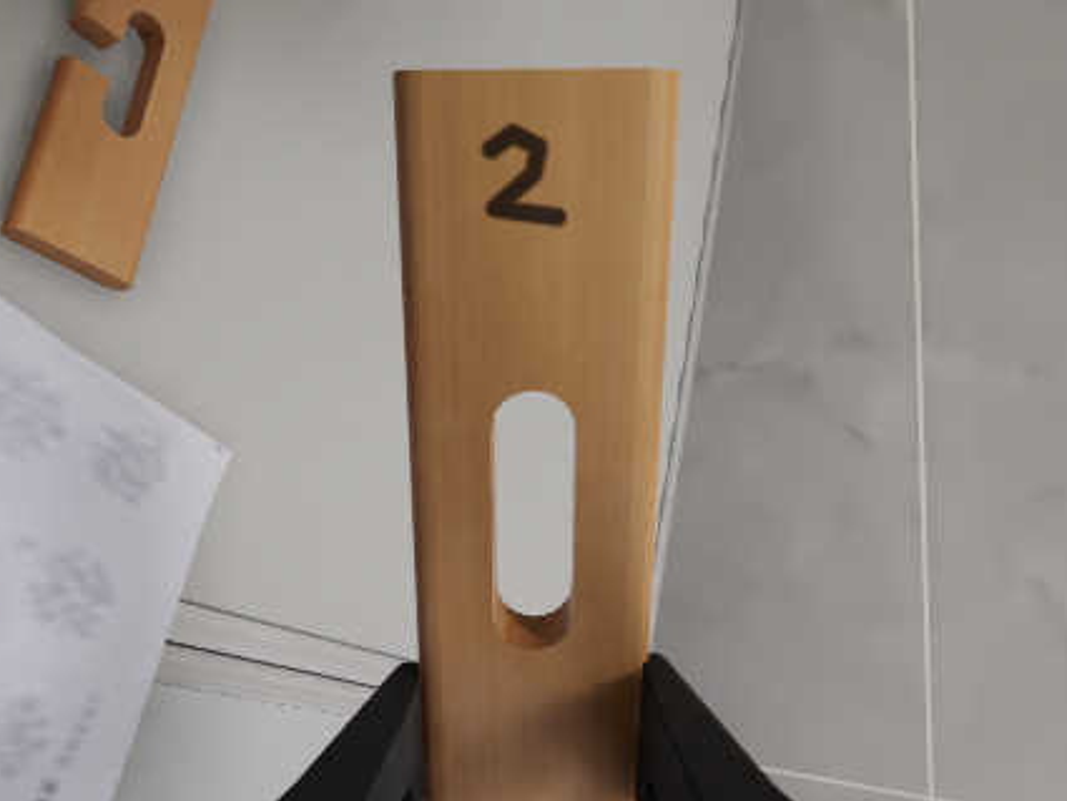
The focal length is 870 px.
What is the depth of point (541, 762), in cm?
10.7
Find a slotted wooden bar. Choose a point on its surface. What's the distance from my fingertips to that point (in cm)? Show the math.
Where the fingertips would meet: pixel (529, 695), depth ≈ 11.3 cm
Slotted wooden bar: pixel (488, 237), depth ≈ 8.6 cm
Forward = object depth - fingertip depth = 8.6 - 11.3 = -2.7 cm
Right of the fingertips ≈ -0.4 cm
Down from the fingertips ≈ -5.2 cm
Distance = sqrt(forward^2 + right^2 + down^2) = sqrt((-2.7)^2 + (-0.4)^2 + (-5.2)^2) = 5.9 cm
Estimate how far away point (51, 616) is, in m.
0.188
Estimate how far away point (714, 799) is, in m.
0.072
